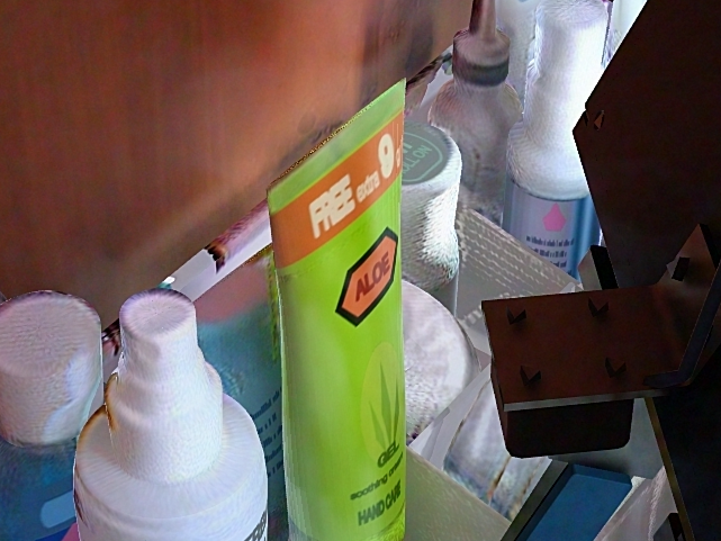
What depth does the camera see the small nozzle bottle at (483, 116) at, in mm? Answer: 502 mm
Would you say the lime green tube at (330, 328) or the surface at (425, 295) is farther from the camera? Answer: the surface at (425, 295)
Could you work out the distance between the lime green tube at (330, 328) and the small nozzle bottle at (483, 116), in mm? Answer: 121 mm
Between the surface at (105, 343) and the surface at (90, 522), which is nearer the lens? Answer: the surface at (90, 522)
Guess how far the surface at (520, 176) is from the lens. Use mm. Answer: 502 mm
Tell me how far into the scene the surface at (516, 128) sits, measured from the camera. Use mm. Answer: 504 mm
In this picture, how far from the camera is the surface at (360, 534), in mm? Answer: 447 mm
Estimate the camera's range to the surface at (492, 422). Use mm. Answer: 461 mm
